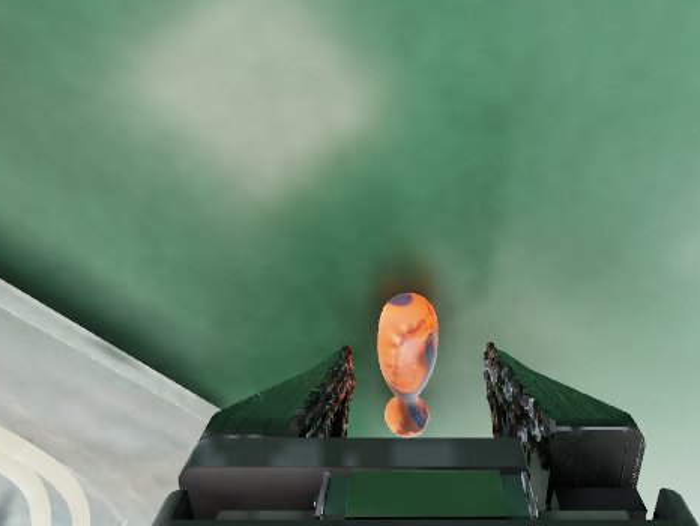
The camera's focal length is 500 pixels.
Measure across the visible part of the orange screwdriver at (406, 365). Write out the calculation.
True span ≈ 2.0 cm
Endpoints: (380, 365), (433, 365)
Span in the image = 433 − 380 = 53 px
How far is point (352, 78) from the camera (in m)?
0.128
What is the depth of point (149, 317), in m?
0.193
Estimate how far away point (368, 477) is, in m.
0.097
